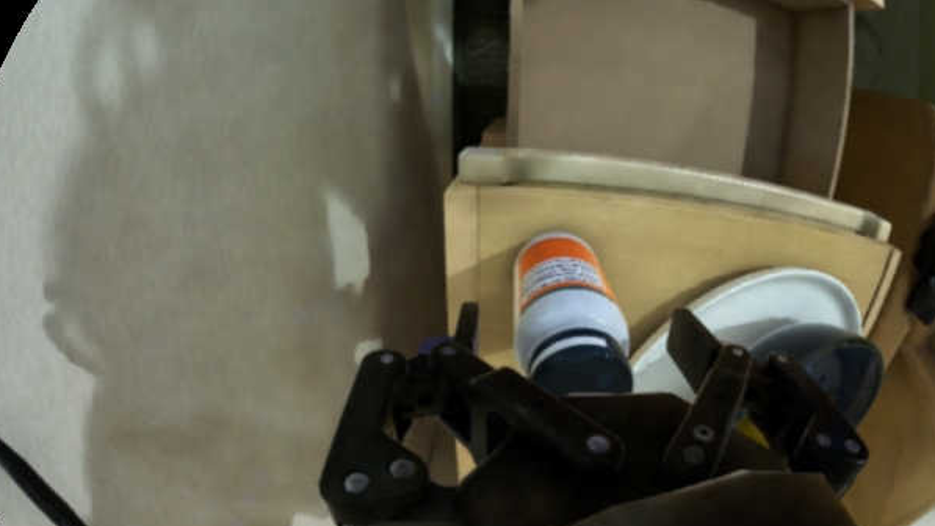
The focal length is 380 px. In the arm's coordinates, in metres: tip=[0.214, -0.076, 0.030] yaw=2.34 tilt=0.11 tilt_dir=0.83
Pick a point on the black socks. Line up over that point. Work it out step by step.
Black socks: pixel (913, 301)
Spot straight below the gripper: (560, 264)
Gap right in the image ≈ 0.444 m
Gap up in the image ≈ -0.020 m
Image right, in the arm's axes = (cos(yaw), sin(yaw)) = (cos(2.34), sin(2.34)) = (-0.696, 0.718)
Image up, in the arm's axes = (-sin(yaw), cos(yaw)) = (-0.718, -0.696)
Move = gap right * image right + gap up * image up = 0.444 * (-0.696, 0.718) + (-0.020) * (-0.718, -0.696) = (-0.295, 0.333) m
New position = tip + move = (0.214, -0.076) + (-0.295, 0.333) = (-0.081, 0.257) m
Length of the move = sqrt((-0.295)^2 + 0.333^2) = 0.445 m
Already lined up (within 0.02 m)? 0.445 >= 0.02, so no
